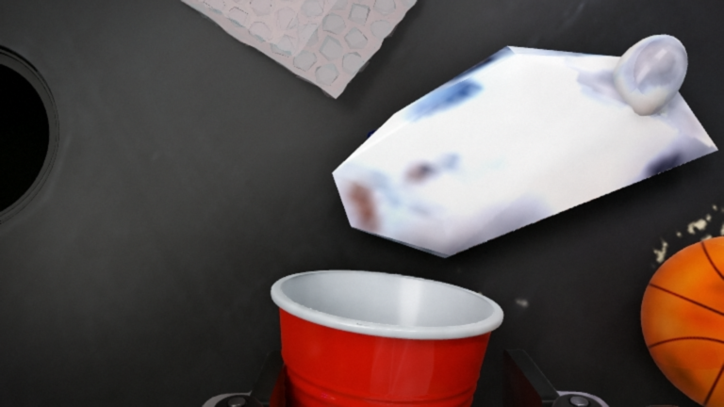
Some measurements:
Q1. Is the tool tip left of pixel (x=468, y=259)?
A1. yes

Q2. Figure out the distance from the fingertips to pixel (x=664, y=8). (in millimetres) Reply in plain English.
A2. The straight-line distance between the gripper tips and pixel (x=664, y=8) is 194 mm.

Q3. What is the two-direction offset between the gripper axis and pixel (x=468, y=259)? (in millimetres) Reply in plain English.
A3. The sideways and vertical offset from the gripper's axis to pixel (x=468, y=259) is 33 mm right and 33 mm up.

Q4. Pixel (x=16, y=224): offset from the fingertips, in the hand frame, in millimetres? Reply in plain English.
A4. For the tool tip to get to pixel (x=16, y=224), move it 156 mm left, 47 mm up and 34 mm forward.

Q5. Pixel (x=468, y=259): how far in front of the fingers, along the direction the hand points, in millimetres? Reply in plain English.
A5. Along where the gripper points, the separation between its tips and pixel (x=468, y=259) is 32 mm.

